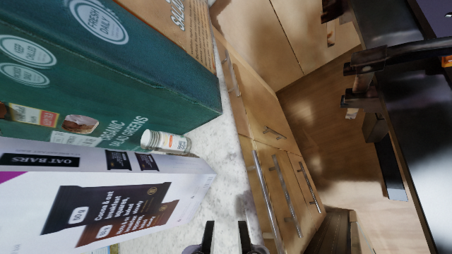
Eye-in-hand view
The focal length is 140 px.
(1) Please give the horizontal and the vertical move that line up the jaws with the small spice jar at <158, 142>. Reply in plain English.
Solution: Shift 139 mm left and 74 mm up.
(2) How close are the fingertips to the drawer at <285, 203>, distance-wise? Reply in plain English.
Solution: About 352 mm from the drawer at <285, 203>.
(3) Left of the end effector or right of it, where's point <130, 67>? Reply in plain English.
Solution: left
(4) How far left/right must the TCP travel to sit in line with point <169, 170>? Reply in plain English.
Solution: Probably 84 mm left.
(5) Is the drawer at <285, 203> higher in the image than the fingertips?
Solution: Yes.
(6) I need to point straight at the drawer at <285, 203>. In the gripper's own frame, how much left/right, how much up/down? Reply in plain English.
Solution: It's 171 mm right and 103 mm down.
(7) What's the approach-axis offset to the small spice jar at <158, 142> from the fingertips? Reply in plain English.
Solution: Roughly 161 mm ahead of the tips.
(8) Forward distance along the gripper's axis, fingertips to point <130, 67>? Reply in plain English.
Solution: Roughly 38 mm ahead of the tips.
